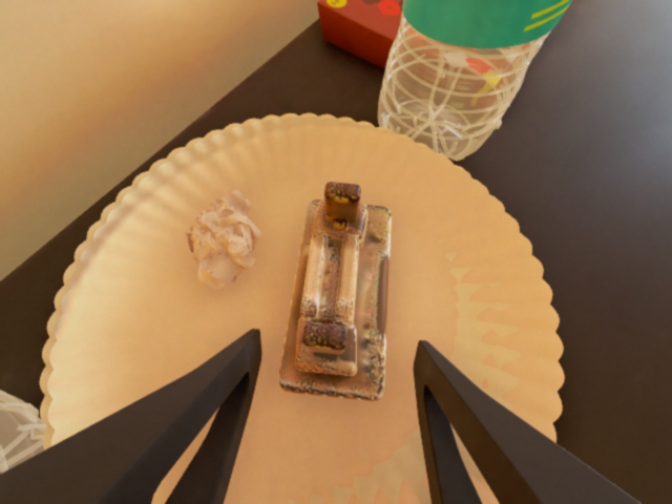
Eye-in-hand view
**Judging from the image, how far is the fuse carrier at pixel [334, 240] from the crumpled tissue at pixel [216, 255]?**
approximately 4.6 cm

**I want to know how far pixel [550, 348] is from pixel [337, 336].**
approximately 8.2 cm

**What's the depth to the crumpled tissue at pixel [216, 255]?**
approximately 11.8 cm

